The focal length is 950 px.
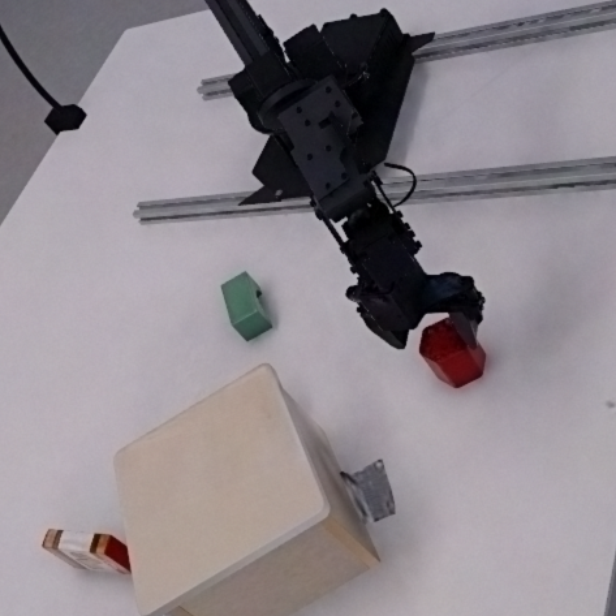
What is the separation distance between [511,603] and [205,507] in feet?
0.714

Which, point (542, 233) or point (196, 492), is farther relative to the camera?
point (542, 233)

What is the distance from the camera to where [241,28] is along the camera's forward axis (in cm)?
67.2

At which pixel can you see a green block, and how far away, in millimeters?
(245,310), 909 millimeters

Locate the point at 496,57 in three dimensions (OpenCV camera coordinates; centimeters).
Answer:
(19.7, -26.1, 99.9)

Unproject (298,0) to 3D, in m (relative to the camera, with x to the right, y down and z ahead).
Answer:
(-0.012, -0.414, 1.264)

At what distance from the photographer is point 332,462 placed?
773mm

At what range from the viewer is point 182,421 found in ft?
2.474

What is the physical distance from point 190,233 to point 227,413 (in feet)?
1.248

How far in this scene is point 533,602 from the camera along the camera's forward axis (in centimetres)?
65.7

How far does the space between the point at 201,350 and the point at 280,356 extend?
0.098m

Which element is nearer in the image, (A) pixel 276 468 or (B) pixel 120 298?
(A) pixel 276 468

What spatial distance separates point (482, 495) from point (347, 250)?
0.212m

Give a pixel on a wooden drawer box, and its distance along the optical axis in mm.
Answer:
(244,486), 688 mm

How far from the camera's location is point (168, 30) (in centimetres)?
139.6

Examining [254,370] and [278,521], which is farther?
[254,370]

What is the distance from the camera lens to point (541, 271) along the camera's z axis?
2.662 feet

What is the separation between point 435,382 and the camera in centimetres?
79.6

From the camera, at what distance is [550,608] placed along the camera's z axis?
2.130ft
